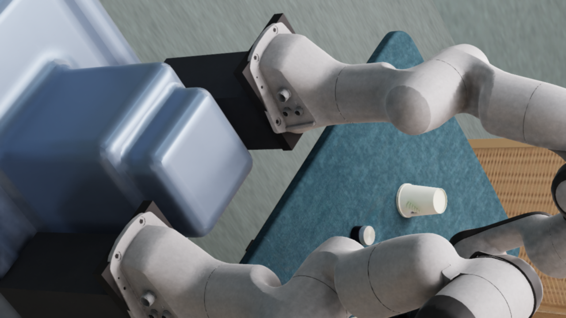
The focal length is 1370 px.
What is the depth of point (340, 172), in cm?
279.3
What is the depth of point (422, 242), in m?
1.944
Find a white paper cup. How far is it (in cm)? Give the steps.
Position in the image: (411, 201)
Endpoints: (397, 200), (447, 200)
Span in pixels = 447 - 397 = 50 px
Actual span ~ 10.5 cm
Distance = focal length * actual span / span in pixels = 1370 * 10.5 / 50 = 287.7 cm
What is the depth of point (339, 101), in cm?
252.6
